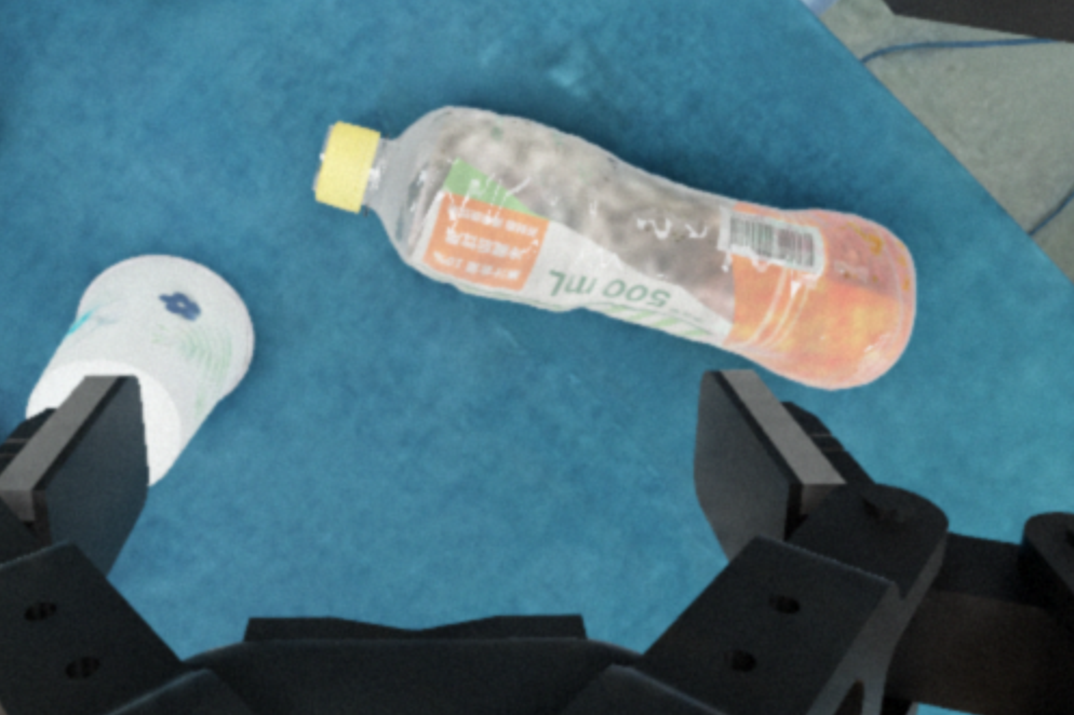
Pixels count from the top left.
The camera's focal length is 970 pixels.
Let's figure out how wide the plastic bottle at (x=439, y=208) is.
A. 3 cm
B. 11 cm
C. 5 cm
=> C
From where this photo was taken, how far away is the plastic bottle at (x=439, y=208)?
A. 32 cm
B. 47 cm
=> A
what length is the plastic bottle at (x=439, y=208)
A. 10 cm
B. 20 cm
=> B
